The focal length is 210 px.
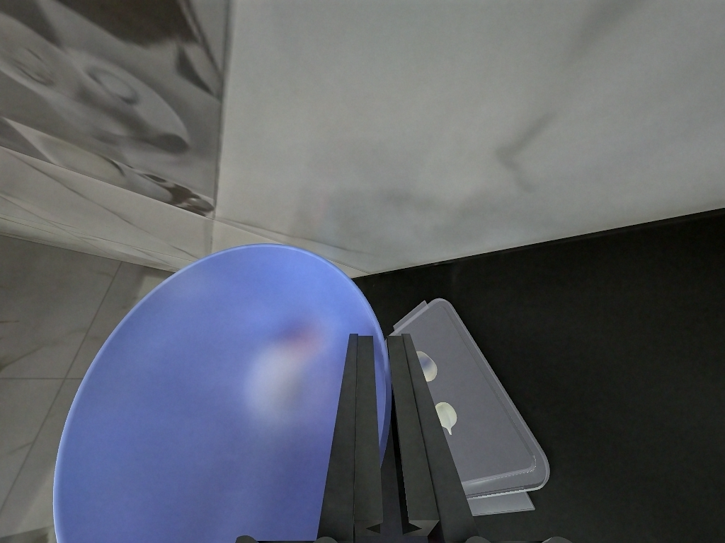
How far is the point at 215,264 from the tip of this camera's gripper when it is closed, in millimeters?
114

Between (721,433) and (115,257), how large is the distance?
4.532 ft

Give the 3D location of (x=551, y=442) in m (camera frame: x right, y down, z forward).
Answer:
(0.167, 0.152, 0.188)

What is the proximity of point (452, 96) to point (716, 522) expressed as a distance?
0.955 ft

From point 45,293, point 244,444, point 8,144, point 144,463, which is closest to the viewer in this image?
point 144,463

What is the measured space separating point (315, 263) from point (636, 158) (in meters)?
0.204

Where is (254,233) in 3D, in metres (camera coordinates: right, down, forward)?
(-0.176, -0.062, 0.345)

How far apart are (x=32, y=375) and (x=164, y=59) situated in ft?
4.172

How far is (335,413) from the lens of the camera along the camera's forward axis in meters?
0.139

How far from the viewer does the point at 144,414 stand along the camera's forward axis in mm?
121

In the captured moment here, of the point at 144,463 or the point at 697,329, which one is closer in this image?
the point at 144,463

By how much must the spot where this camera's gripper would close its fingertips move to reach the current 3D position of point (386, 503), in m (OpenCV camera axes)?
(0.025, 0.282, 0.185)

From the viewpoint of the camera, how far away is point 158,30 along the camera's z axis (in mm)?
103

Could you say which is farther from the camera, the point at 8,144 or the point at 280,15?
the point at 8,144

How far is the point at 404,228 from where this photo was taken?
253 millimetres

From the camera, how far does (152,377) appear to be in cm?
12.9

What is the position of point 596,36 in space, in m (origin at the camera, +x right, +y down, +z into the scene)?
(0.092, -0.092, 0.083)

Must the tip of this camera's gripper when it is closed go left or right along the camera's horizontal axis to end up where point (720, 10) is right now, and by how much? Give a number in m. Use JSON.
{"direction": "right", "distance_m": 0.114}

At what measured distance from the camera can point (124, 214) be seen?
352mm

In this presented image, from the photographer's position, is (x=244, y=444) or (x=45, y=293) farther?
(x=45, y=293)

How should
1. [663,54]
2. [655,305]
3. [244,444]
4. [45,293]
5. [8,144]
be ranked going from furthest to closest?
[45,293], [8,144], [655,305], [244,444], [663,54]

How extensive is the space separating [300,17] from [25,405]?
137.4 cm

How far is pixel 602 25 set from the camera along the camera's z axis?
80 millimetres

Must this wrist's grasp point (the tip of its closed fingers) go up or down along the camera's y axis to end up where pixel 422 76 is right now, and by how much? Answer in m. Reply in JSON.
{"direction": "up", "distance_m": 0.138}

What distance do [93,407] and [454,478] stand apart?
166 mm

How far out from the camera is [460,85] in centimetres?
10.5

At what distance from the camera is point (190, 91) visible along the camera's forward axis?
130 millimetres
